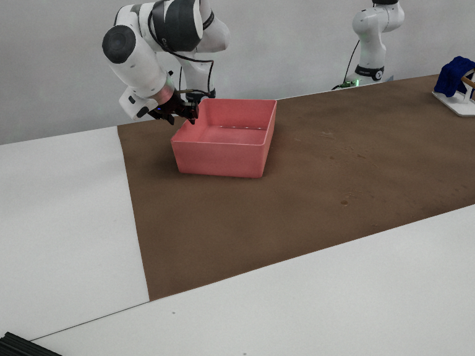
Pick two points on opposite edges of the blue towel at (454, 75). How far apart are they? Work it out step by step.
Actual size ~ 16.1 cm
Endpoints: (447, 97), (462, 57)
Size in the image = sqrt((462 - 447)**2 + (97 - 57)**2) = 43 px
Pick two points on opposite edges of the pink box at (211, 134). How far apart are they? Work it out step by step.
Actual size ~ 26.1 cm
Endpoints: (175, 132), (271, 139)
Size in the image = sqrt((271 - 175)**2 + (139 - 132)**2) = 96 px
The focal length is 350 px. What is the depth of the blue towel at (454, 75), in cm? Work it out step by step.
Distance from the camera = focal length * actual size / size in the image = 350 * 16.1 / 43 = 131.0 cm
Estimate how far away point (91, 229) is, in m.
0.761
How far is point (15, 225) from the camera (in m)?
0.783
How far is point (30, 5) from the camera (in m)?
1.448
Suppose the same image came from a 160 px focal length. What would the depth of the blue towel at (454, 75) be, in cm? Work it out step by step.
Distance from the camera = focal length * actual size / size in the image = 160 * 16.1 / 43 = 59.9 cm
